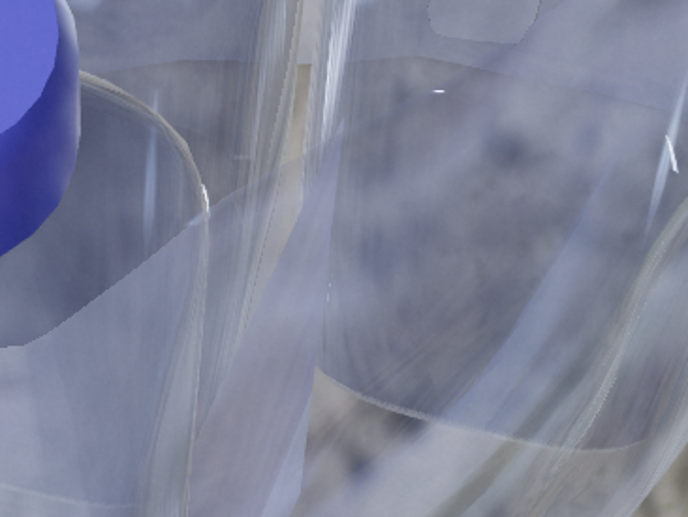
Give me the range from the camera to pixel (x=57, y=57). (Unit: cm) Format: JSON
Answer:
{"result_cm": 51.0}
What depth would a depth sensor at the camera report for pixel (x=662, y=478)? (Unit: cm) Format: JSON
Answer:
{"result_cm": 69.2}
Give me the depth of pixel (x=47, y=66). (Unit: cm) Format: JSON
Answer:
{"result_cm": 50.9}
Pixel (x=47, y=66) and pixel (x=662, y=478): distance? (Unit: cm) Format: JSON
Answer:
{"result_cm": 20.1}
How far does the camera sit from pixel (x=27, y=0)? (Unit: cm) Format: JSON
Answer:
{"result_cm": 51.2}
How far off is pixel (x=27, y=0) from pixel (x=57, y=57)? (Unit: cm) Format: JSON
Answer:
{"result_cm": 0.7}
